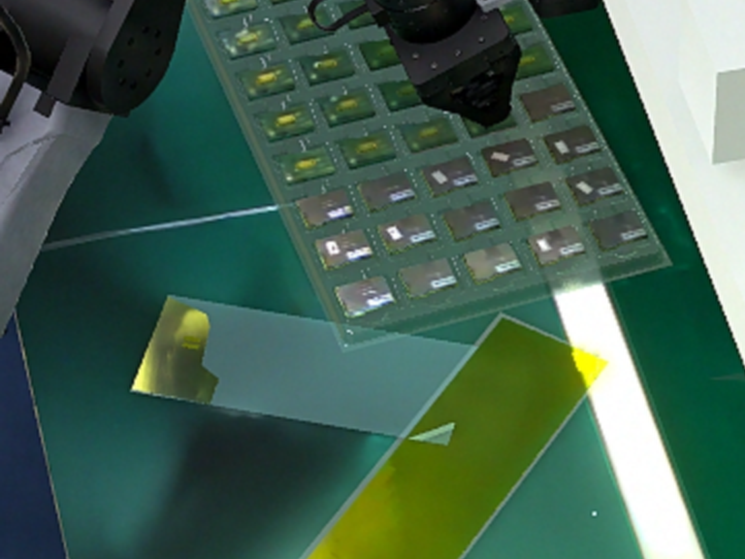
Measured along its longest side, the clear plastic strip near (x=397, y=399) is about 0.18 m.
